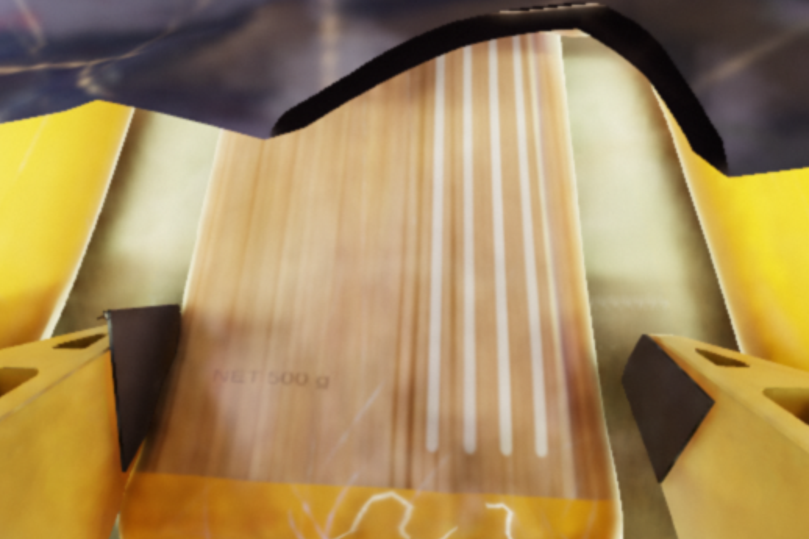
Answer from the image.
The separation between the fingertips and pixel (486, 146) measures 4.4 cm.
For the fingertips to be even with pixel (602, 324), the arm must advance 1.4 cm.
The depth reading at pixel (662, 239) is 11.4 cm.
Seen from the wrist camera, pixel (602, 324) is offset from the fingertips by 4.5 cm right.
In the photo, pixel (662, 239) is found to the right of the gripper.
